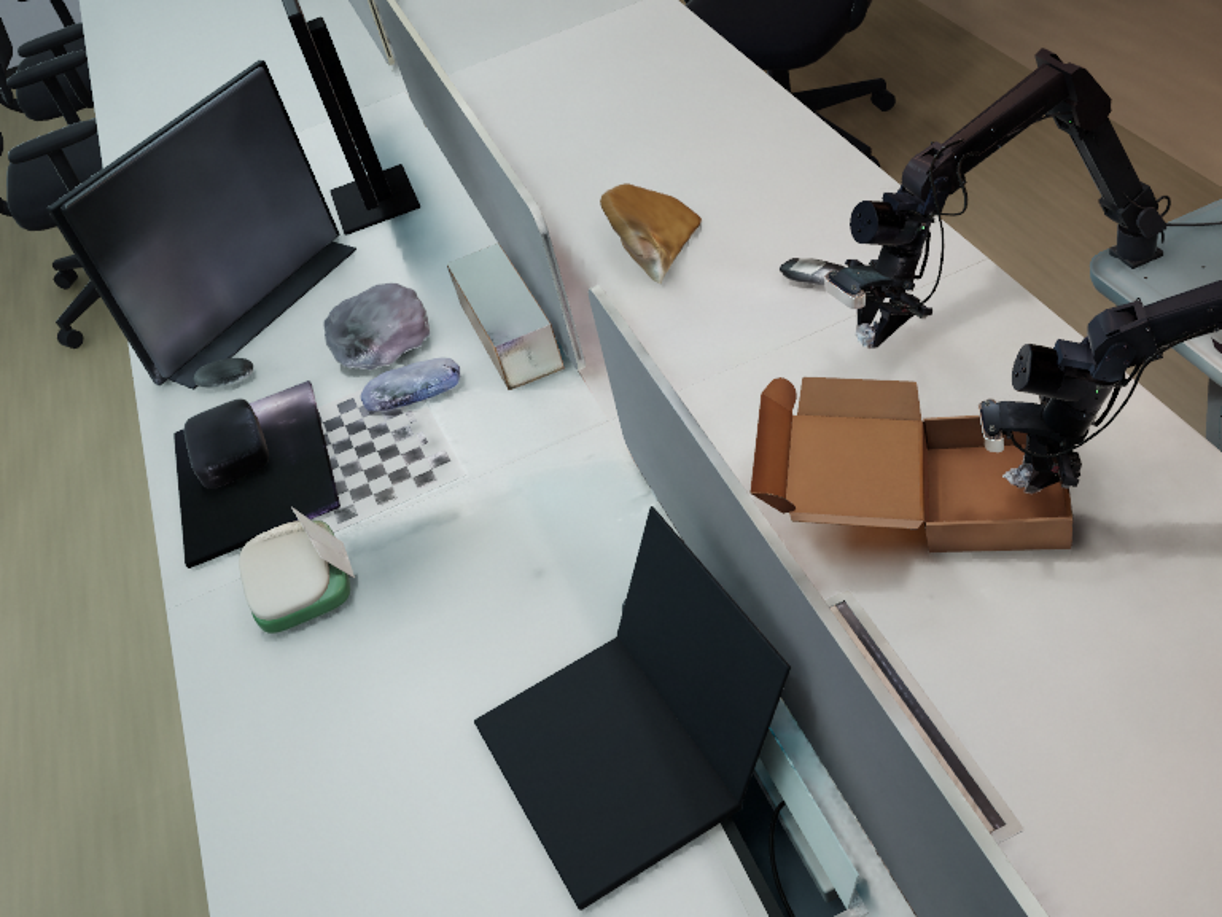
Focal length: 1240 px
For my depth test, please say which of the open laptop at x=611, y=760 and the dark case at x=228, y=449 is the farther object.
The dark case is the more distant one.
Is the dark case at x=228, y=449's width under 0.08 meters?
Nope
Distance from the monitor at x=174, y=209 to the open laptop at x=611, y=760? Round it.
Around 1.3 meters.
